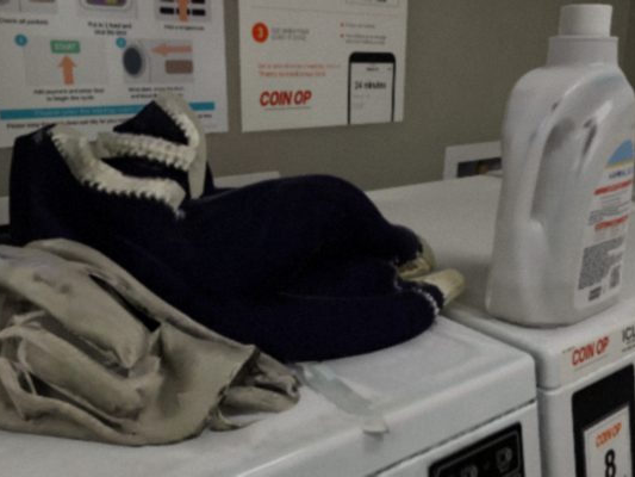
foreground pick, the spot at pixel (x=313, y=156) vs the white detergent bottle seen at (x=543, y=154): the white detergent bottle seen at (x=543, y=154)
foreground pick, the beige cloth seen at (x=104, y=358) vs the navy garment seen at (x=299, y=260): the beige cloth
foreground pick, the spot at pixel (x=372, y=178) vs the spot at pixel (x=579, y=315): the spot at pixel (x=579, y=315)
foreground pick, the spot at pixel (x=471, y=76) vs the spot at pixel (x=186, y=119): the spot at pixel (x=186, y=119)
foreground pick, the spot at pixel (x=478, y=127) vs the spot at pixel (x=614, y=392): the spot at pixel (x=614, y=392)
